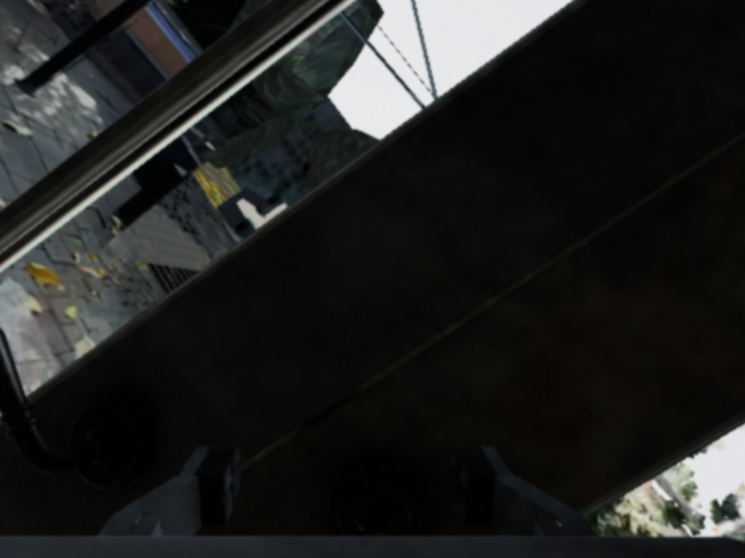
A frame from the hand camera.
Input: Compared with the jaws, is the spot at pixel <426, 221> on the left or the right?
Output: Right
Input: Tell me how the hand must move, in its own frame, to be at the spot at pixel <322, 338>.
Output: Left by 1 centimeter; up by 0 centimeters; forward by 12 centimeters
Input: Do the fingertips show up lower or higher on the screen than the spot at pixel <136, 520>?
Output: Higher
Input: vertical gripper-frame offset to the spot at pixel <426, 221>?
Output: Up by 8 centimeters
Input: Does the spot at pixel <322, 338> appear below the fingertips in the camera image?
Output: No
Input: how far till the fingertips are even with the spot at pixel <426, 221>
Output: 13 centimeters
